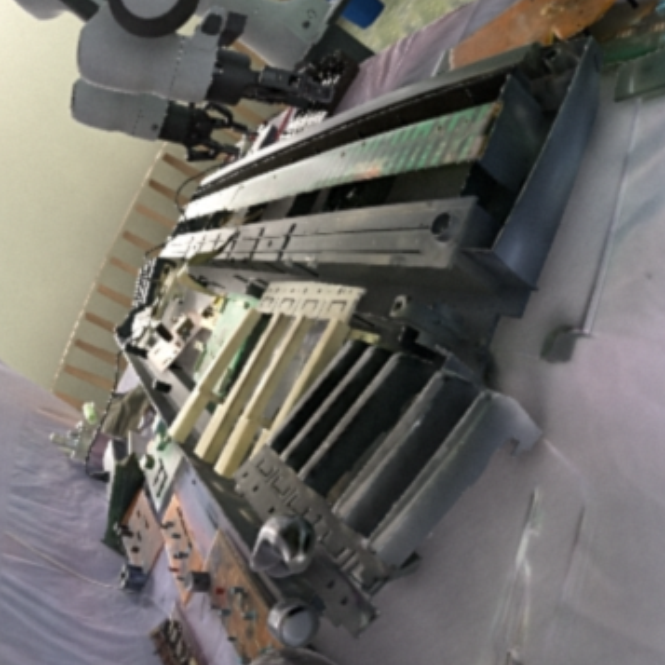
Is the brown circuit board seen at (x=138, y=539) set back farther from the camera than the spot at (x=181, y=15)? yes
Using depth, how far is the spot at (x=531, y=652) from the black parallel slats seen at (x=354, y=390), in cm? 17.0
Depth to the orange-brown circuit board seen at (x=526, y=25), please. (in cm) 35.0
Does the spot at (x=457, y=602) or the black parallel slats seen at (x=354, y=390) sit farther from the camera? black parallel slats seen at (x=354, y=390)
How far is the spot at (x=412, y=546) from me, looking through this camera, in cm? 20.7
